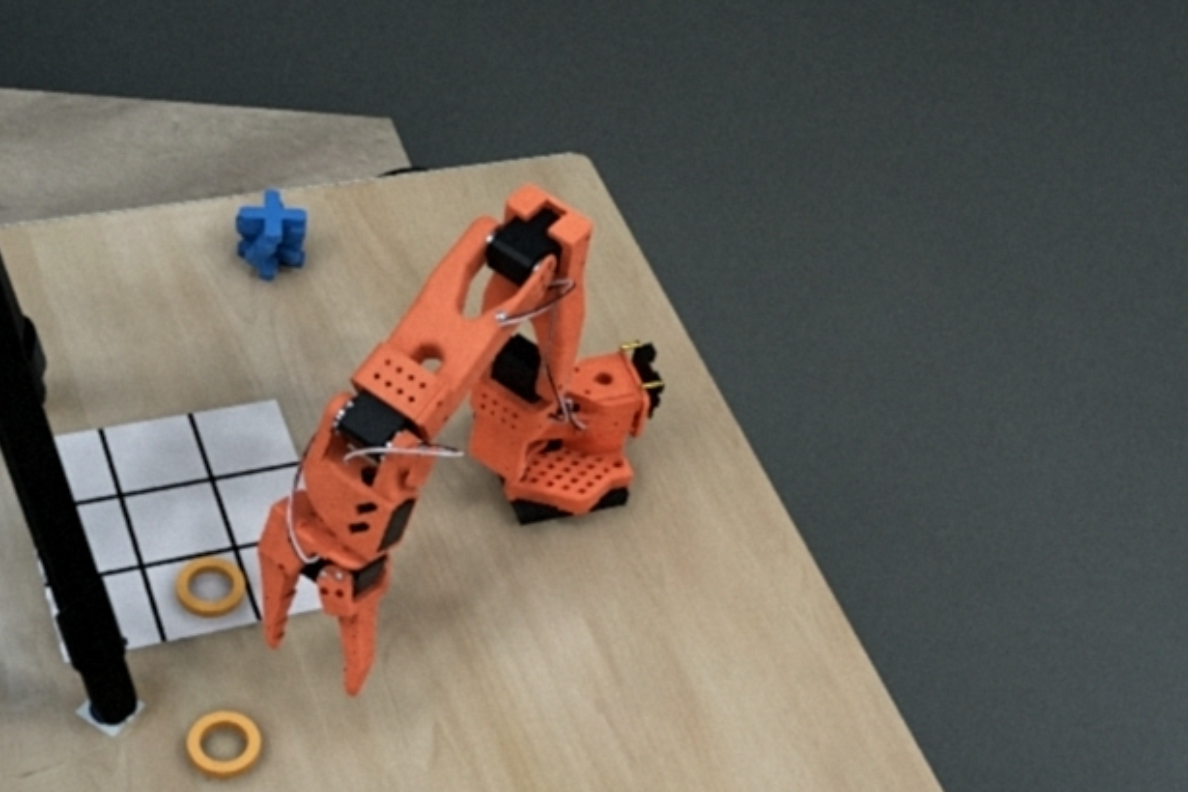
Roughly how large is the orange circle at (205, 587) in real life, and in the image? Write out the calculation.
Physical size ≈ 4.2 cm
Edges: (176, 587), (245, 587)
Apparent size = 245 - 176 = 69 px
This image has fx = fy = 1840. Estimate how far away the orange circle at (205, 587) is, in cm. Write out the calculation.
Distance from the camera = focal length · physical size / apparent size = 1840 · 4.2 / 69 = 112.0 cm
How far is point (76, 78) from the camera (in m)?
2.524
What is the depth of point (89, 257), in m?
1.320
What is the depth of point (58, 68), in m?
2.529
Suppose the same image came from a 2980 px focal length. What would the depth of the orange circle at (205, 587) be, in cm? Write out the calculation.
Distance from the camera = focal length · physical size / apparent size = 2980 · 4.2 / 69 = 181.4 cm
